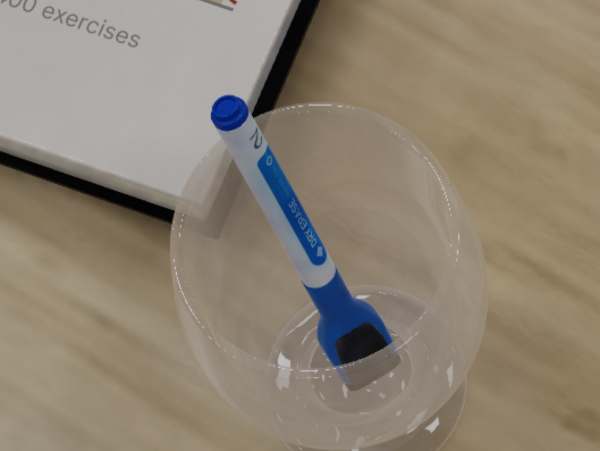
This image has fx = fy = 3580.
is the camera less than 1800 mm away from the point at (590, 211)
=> Yes.
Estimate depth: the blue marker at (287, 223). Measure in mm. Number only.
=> 980
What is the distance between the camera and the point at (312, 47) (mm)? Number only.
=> 1121
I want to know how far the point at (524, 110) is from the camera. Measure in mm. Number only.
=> 1106
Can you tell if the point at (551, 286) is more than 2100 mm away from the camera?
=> No.
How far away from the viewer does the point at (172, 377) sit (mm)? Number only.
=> 1091
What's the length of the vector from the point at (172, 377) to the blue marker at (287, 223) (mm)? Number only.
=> 125
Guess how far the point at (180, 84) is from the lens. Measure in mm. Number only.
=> 1089
